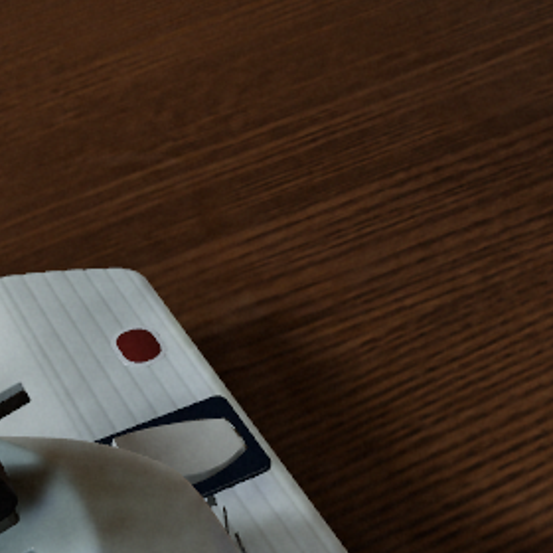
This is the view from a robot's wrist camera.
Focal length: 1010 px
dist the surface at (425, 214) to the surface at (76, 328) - 2.7 inches
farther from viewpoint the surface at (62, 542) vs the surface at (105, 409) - the surface at (105, 409)
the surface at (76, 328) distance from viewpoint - 6.1 inches
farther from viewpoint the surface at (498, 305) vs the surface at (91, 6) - the surface at (91, 6)
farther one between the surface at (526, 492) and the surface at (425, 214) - the surface at (425, 214)
